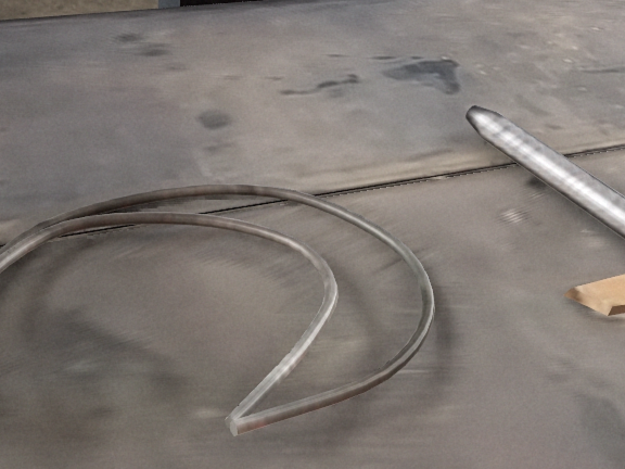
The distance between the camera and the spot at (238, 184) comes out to 6.9 inches.
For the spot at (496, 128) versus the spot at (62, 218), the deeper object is the spot at (496, 128).
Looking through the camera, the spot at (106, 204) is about 6.5 inches away.
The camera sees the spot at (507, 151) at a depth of 7.5 inches.
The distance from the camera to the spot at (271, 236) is 6.3 inches.
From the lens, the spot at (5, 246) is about 6.0 inches away.
